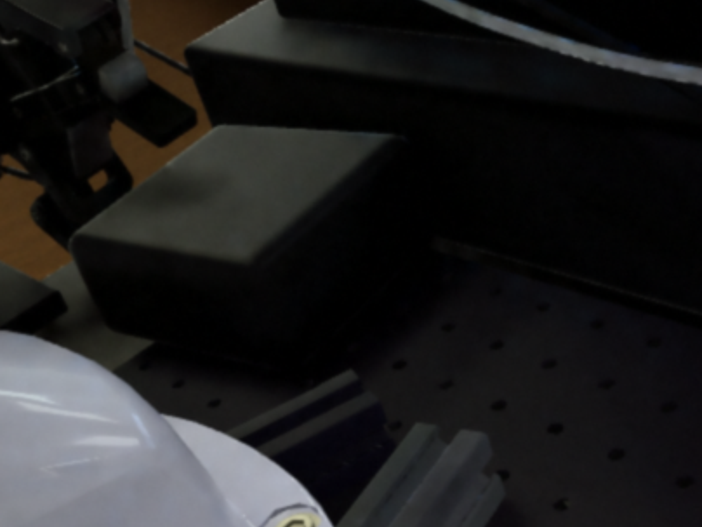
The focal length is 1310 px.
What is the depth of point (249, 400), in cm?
48.4
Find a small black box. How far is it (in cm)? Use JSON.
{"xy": [230, 232], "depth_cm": 48.8}
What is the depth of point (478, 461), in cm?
38.2
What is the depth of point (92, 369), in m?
0.32
